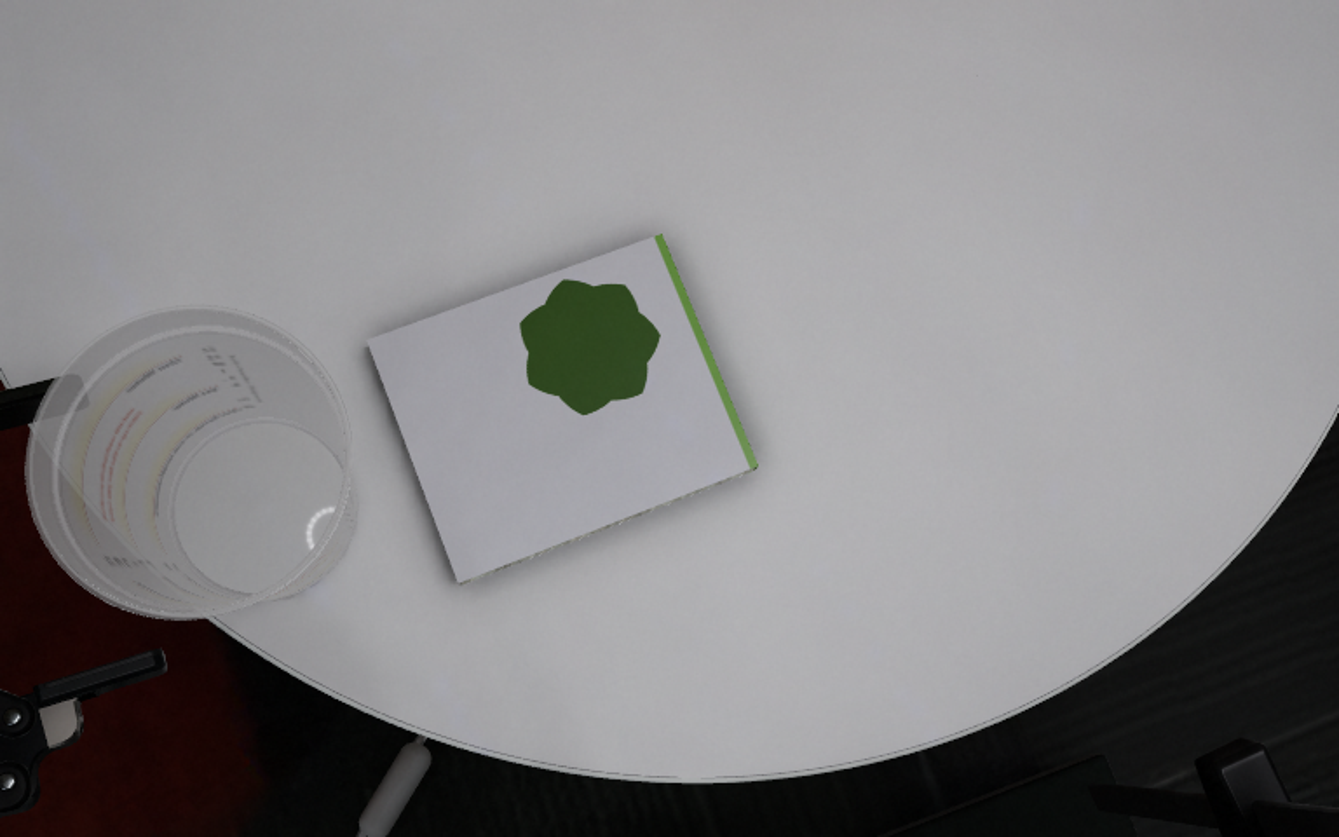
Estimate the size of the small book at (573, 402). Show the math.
True span ≈ 11.8 cm
Edge pixels: (413, 463), (711, 350)
Apparent span = √((711 - 413)² + (463 - 350)²) = 319 px
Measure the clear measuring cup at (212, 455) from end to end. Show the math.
True span ≈ 9.3 cm
Edge pixels: (29, 502), (350, 421)
Apparent span = √((350 - 29)² + (502 - 421)²) = 331 px
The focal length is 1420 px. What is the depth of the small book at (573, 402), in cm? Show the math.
Depth = focal length × true span / apparent span = 1420 × 11.8 / 319 = 52.5 cm
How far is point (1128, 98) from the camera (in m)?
0.58
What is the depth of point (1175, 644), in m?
1.29
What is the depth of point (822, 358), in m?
0.55
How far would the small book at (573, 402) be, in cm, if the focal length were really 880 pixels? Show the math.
Depth = focal length × true span / apparent span = 880 × 11.8 / 319 = 32.6 cm
